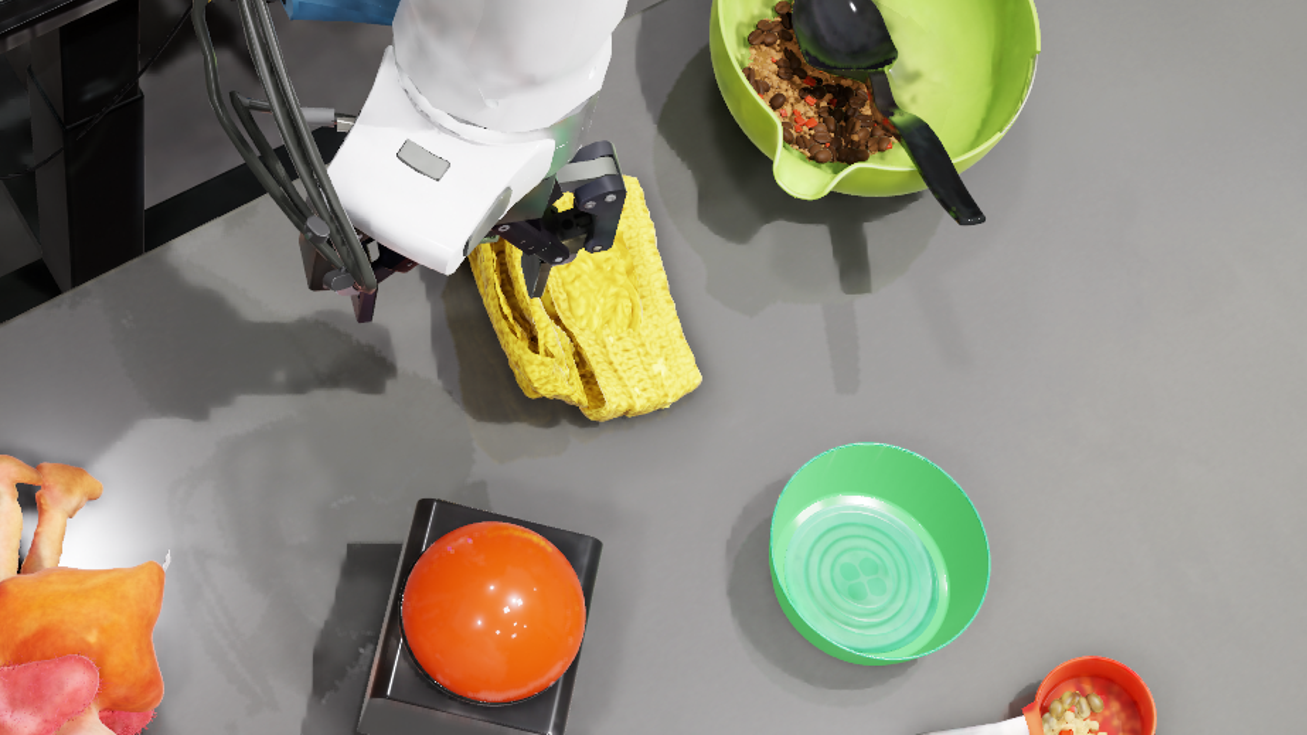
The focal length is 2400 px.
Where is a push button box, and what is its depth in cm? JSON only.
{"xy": [462, 629], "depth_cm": 112.7}
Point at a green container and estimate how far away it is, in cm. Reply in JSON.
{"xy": [895, 514], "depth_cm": 131.0}
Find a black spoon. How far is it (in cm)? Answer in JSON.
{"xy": [823, 2], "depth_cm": 141.3}
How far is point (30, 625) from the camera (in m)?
1.13
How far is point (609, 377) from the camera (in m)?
1.29
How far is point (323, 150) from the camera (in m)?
2.27
